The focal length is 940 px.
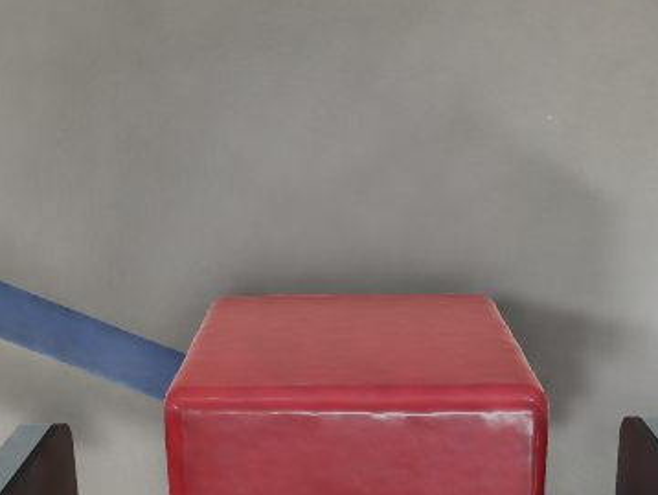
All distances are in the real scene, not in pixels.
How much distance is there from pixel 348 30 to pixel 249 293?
1.87 inches

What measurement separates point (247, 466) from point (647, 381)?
0.084 m

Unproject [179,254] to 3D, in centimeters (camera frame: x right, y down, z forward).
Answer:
(-2.6, 0.1, 16.4)

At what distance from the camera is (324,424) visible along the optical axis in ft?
0.384

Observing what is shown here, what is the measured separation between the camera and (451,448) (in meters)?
0.118

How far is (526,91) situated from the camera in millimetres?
158

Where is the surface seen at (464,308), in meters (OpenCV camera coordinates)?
(0.022, 0.010, 0.153)

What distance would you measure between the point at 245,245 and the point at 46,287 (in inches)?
1.42

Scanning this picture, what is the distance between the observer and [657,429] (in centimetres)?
13.5

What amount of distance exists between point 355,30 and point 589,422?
0.081 meters

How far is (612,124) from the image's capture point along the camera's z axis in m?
0.159

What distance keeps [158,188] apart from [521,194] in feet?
0.202

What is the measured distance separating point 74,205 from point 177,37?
1.32 inches

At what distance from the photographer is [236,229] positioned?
0.163 m

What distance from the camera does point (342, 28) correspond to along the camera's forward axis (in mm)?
156

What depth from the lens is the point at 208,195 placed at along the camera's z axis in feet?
0.532

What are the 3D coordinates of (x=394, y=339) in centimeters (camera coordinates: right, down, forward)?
(1.0, 1.3, 13.7)

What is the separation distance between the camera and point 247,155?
16.1 cm
